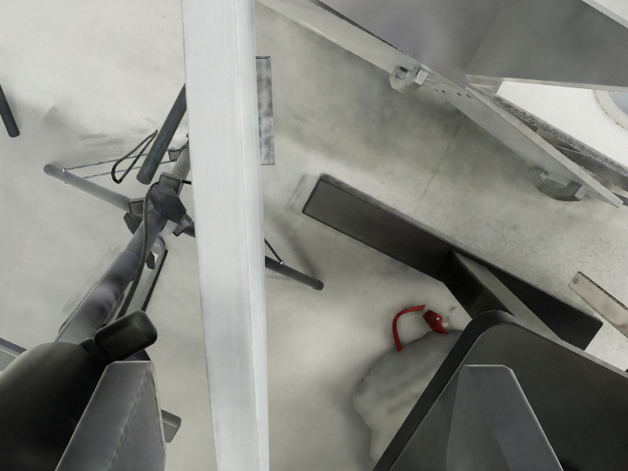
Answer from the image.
Prompt: Depth reading at the white panel at (236, 76)? Use cm. Round it. Answer in JSON.
Response: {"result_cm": 10}

Prompt: camera to the spot at (597, 325) longer than camera to the spot at (214, 223)? Answer in JSON.
Response: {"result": true}

Prompt: Let me know the depth of the spot at (550, 342). Use cm. Round it. Answer in JSON.
Response: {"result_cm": 32}

Prompt: Which one is farther, camera-wise: the spot at (384, 382) or the spot at (581, 11)? Answer in JSON.
Response: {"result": "spot at (384, 382)"}

Prompt: Measure the spot at (597, 325) to the white panel at (236, 76), straight line. Use cm. Round it. Answer in JSON.
Response: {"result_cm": 114}

Prompt: Estimate the distance from the camera to the spot at (239, 374). Use cm. Round it. Answer in JSON.
Response: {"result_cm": 11}

Prompt: In this picture, how far from the camera is the spot at (130, 338)? Use cm. Round it. Answer in JSON.
Response: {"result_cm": 19}

